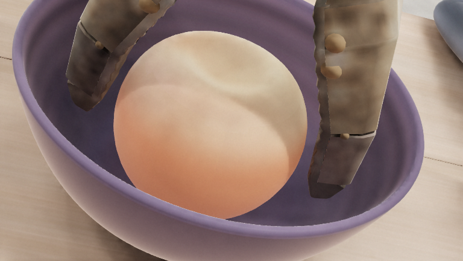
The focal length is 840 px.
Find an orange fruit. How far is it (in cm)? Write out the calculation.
Location: (171, 122)
Edges: (119, 91), (302, 152)
Size in pixels = sqrt((302 - 119)^2 + (152 - 91)^2) = 193 px
True size: about 7.1 cm
Distance = focal length * true size / size in pixels = 840 * 7.1 / 193 = 30.9 cm
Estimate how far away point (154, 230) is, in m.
0.261
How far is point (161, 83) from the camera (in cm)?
29.4
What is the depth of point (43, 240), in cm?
31.0
